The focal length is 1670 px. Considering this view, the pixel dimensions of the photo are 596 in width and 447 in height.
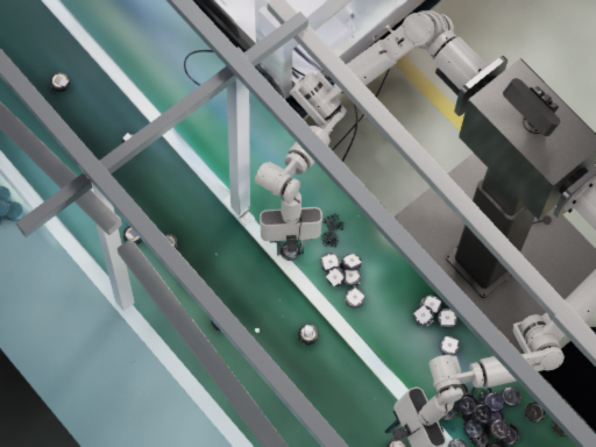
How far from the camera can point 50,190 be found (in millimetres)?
4614

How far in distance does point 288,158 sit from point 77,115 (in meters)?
0.74

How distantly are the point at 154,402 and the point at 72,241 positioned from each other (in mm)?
508

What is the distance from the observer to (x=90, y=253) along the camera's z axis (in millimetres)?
4550

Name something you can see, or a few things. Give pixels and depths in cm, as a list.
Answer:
- dark round cover (485, 416): 437.0 cm
- grey metal post (235, 143): 415.1 cm

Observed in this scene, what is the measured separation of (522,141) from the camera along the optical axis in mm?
4074

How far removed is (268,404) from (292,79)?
95.2 cm

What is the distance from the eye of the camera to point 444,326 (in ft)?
14.69

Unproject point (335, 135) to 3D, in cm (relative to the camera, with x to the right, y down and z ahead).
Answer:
(12.5, -29.0, 549.9)

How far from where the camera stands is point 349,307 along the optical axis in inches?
177.35

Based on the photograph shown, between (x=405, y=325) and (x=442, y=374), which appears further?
(x=405, y=325)

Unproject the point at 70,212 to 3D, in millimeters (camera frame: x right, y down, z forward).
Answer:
(-626, -30, 4592)

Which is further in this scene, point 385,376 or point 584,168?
point 385,376

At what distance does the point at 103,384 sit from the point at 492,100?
4.168ft

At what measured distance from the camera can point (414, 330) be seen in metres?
4.49

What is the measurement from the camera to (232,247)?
4565 mm

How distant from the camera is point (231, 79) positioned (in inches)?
147.97

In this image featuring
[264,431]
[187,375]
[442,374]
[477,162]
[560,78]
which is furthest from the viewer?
[560,78]
